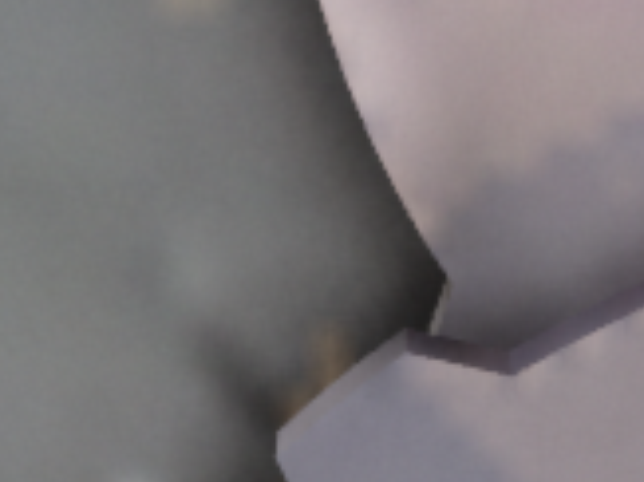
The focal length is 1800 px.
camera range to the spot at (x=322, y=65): 0.077 metres.
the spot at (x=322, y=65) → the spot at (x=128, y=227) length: 0.012 metres.
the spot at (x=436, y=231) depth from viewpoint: 0.077 metres.
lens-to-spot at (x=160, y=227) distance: 0.081 metres.
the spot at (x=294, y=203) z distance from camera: 0.081 metres.
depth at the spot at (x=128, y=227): 0.081 metres.
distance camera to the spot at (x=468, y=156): 0.075 metres.
